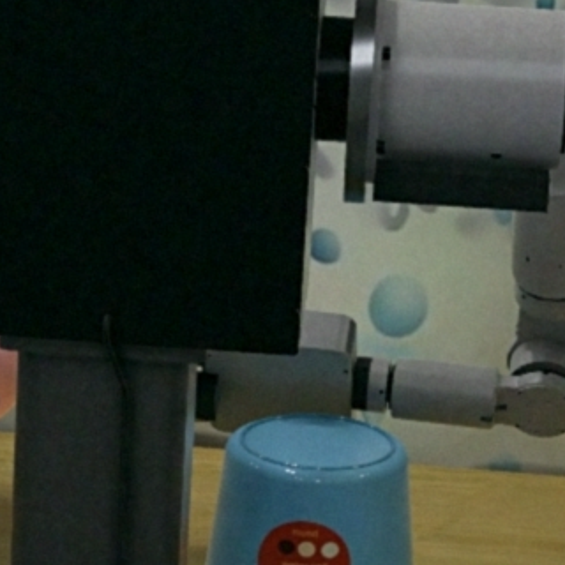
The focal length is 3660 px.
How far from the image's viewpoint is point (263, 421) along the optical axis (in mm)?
3094

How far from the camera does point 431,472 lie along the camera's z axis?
3490mm

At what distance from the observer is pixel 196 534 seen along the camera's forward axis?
3.308 metres

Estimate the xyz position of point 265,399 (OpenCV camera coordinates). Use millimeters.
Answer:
(-15, 102, 3171)

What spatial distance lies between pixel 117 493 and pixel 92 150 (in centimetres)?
26.5

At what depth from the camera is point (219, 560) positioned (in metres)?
3.044

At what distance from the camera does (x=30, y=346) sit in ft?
8.566

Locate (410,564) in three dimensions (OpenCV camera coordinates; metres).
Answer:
(0.107, 0.235, 3.063)

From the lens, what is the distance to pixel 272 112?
2539 millimetres

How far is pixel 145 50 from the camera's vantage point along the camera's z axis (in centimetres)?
253.0

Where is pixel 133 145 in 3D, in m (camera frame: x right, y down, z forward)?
(-0.104, -0.096, 2.552)

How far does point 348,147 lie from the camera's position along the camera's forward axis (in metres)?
2.545

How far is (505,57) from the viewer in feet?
8.394

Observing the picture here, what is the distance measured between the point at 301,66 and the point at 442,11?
123 millimetres

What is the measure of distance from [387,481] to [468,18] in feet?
1.832

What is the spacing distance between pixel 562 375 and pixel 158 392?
23.83 inches

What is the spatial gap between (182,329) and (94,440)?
0.382 ft
